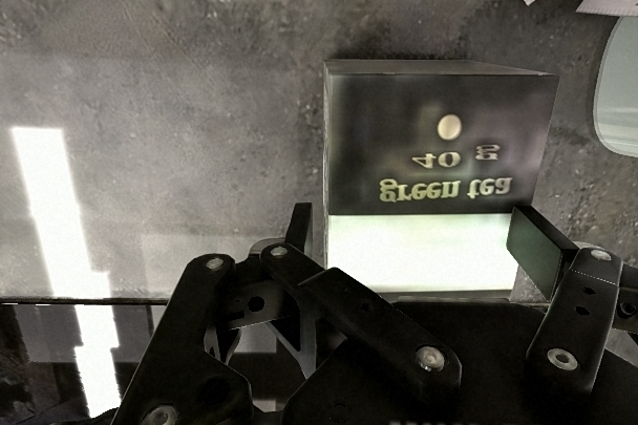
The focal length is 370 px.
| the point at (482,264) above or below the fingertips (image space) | below |
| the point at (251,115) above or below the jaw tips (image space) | above |
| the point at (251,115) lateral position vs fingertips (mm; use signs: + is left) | 84 |
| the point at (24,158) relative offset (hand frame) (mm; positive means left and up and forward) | 223, 6, 56 |
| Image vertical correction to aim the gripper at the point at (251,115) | up |
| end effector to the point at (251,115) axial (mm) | 66 |
